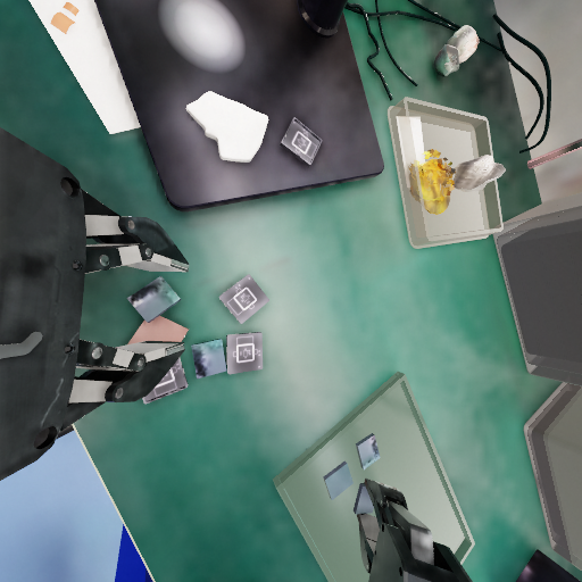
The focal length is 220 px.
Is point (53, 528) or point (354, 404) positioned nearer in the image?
point (354, 404)

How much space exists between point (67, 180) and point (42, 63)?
0.763 feet

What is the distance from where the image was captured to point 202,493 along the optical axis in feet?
0.701

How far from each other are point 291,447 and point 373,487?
0.107 m

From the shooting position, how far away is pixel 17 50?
6.82 inches

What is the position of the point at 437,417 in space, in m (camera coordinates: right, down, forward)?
(0.224, 0.194, 0.338)

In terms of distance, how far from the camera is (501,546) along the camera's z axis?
0.390 meters

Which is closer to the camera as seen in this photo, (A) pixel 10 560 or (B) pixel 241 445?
(B) pixel 241 445

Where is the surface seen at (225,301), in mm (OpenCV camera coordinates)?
(-65, 11, 220)

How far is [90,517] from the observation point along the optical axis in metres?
0.792

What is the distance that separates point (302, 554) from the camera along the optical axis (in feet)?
0.821

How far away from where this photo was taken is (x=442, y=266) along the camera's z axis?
0.352m

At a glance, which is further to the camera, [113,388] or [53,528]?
[53,528]

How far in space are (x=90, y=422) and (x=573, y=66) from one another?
40.51 inches

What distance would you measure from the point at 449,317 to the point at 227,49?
447mm

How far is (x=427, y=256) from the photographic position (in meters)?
0.340

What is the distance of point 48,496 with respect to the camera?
29.62 inches
